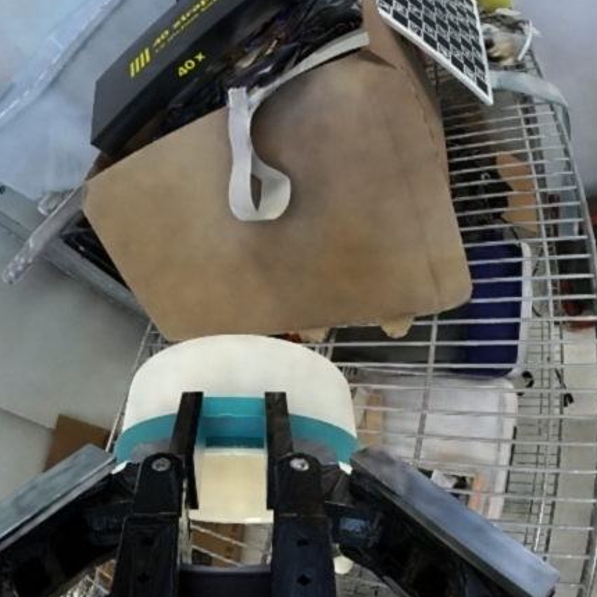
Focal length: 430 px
To aim straight at the black box located at (x=140, y=82), how far up or down in the gripper frame should the gripper travel? (in centimeters) up: 17.6
Do you need to move left to be aligned with the black box located at (x=140, y=82)? Return a boolean. true
The white looped strap located at (x=245, y=158): offset from the fingertips, in the hand frame? (in centimeters) right: 0.3, up: 9.3, forward: 18.2
Question for the scene: gripper goes 10 centimetres ahead in its facing direction — is the black box located at (x=140, y=82) still beyond it? Return a boolean. true
